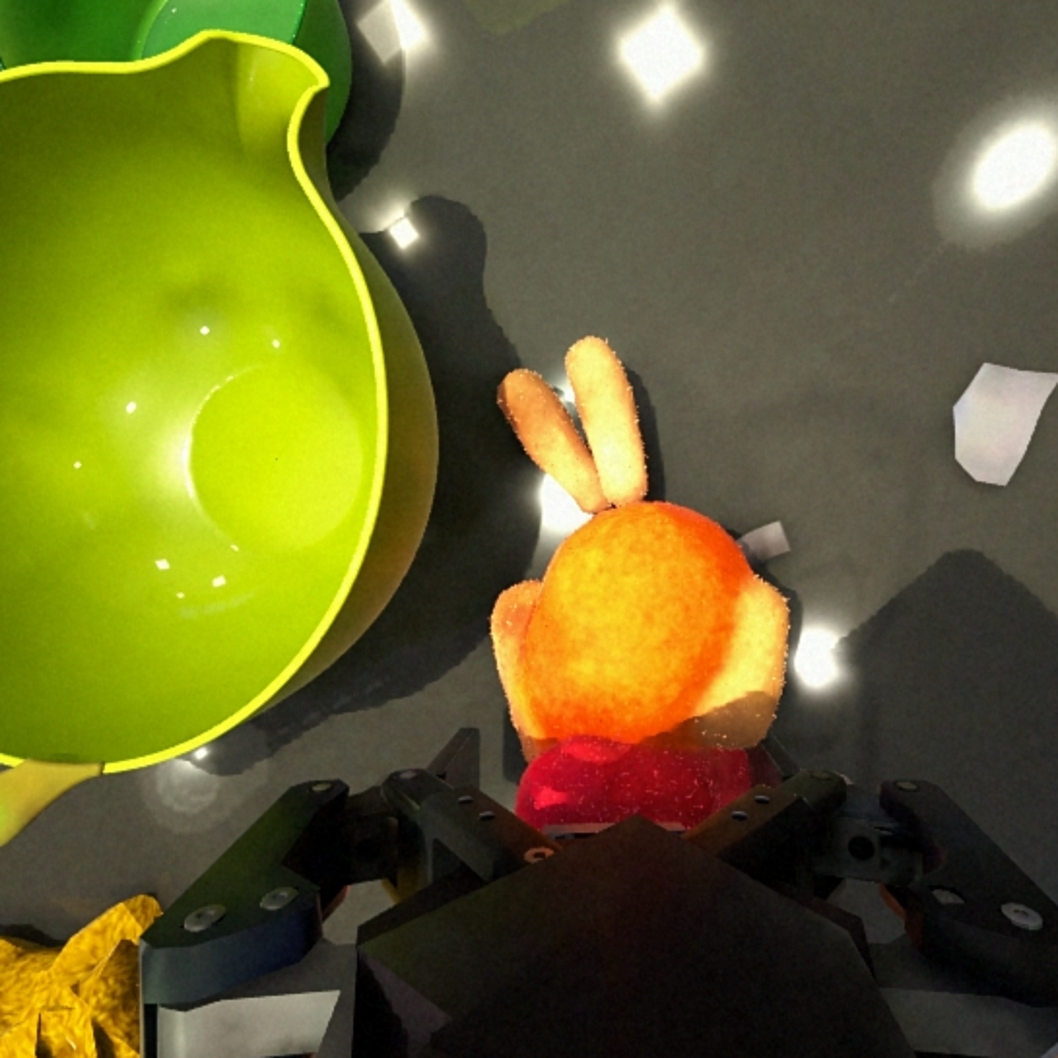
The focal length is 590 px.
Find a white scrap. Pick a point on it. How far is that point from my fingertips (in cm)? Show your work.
Where the fingertips would meet: at (614, 748), depth ~ 20.0 cm
White scrap: at (1006, 433), depth ~ 21.0 cm
Forward = object depth - fingertip depth = 21.0 - 20.0 = 1.0 cm
Right of the fingertips ~ 14.0 cm
Down from the fingertips ~ -10.8 cm
Total distance = sqrt(forward**2 + right**2 + down**2) = sqrt(1.0**2 + 14.0**2 + (-10.8)**2) = 17.7 cm
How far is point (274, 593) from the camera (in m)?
0.234
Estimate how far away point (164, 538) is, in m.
0.239
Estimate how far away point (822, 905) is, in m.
0.100
